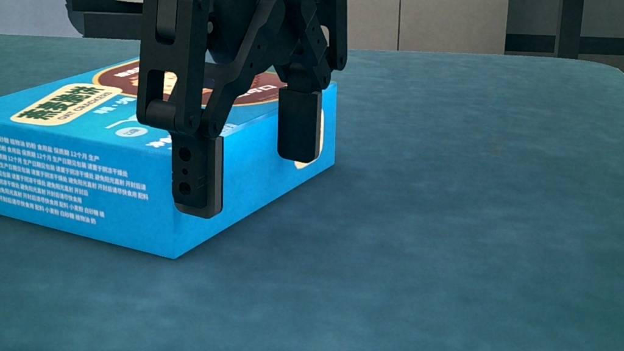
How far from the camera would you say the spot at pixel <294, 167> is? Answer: 550 millimetres from the camera.
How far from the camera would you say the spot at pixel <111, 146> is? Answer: 460 millimetres from the camera.
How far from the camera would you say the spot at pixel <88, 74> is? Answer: 584 millimetres from the camera.
